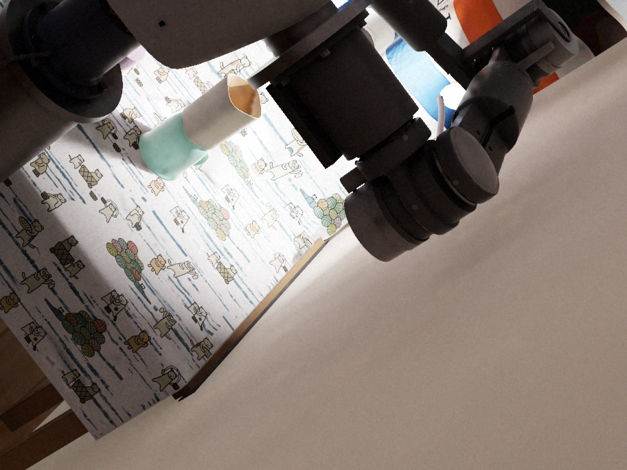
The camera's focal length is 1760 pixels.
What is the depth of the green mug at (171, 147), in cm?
269.0
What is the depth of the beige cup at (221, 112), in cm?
262.3
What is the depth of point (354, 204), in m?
2.057
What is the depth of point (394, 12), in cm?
227.8
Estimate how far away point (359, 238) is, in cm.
205.1
